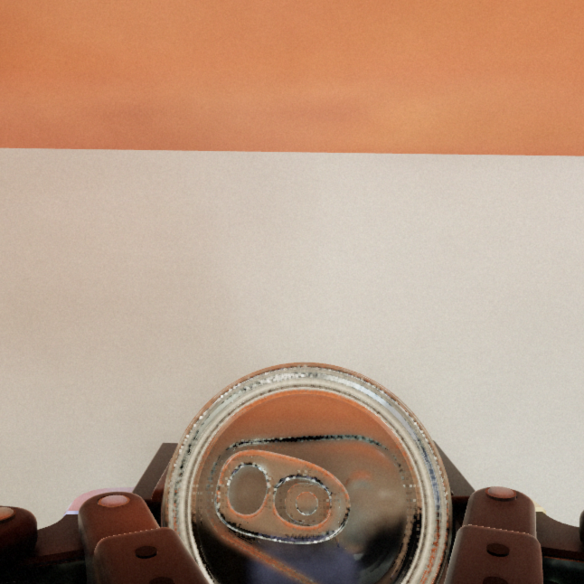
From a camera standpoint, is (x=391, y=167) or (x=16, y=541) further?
(x=391, y=167)

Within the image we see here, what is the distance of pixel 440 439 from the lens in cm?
22.3

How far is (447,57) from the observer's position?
213mm

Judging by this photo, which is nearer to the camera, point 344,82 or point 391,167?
point 344,82

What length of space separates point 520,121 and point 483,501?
18.3 centimetres

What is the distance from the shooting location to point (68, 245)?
9.80 inches

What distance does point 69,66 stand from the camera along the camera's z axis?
21.7 cm

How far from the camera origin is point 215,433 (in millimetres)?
120

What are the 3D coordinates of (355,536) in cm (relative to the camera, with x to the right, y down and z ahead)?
(1.2, 4.5, 11.3)

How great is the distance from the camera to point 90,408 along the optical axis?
8.80 inches

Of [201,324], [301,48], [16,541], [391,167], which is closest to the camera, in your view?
[16,541]

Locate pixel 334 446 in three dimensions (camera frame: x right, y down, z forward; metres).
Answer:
(0.008, 0.030, 0.119)

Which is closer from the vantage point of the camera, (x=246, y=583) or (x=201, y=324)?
(x=246, y=583)

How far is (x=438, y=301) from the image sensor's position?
0.243 metres

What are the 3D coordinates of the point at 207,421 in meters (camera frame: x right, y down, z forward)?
(-0.017, 0.025, 0.119)

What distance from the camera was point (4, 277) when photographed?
243 mm

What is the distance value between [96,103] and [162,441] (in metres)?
0.132

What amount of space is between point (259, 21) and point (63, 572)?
0.168m

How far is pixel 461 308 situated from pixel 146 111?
147 millimetres

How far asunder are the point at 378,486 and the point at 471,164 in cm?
18.9

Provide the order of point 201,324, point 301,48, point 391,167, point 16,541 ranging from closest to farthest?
point 16,541 → point 301,48 → point 201,324 → point 391,167

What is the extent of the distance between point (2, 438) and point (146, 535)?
6.17 inches

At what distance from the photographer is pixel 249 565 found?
11.1cm
